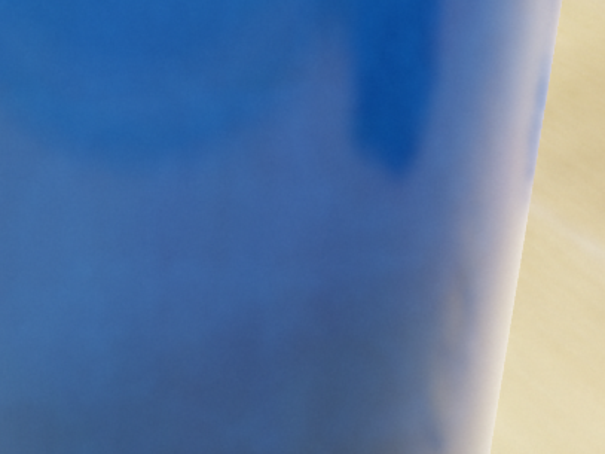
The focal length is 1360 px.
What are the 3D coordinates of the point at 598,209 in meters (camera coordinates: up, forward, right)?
(0.005, 0.367, 0.078)

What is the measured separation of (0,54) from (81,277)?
16mm

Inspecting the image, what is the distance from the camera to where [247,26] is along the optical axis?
0.080 metres

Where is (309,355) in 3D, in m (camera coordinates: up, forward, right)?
(-0.009, 0.096, 0.001)

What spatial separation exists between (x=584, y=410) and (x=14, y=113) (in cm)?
23.5

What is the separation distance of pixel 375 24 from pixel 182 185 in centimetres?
1.6

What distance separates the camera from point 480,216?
0.101 m

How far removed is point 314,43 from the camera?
8.2 centimetres

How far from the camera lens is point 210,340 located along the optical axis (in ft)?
0.303

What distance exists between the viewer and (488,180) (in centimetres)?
10.0

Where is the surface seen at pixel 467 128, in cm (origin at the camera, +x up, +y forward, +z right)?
(0.7, 9.4, 1.1)

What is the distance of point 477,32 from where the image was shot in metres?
0.090

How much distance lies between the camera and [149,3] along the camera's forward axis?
7.8 cm

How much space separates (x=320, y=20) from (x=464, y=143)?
18 millimetres

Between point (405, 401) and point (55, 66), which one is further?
point (405, 401)

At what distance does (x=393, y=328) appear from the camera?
0.099 m

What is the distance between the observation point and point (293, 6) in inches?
3.17

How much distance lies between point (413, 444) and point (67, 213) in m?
0.037

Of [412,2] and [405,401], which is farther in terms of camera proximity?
[405,401]
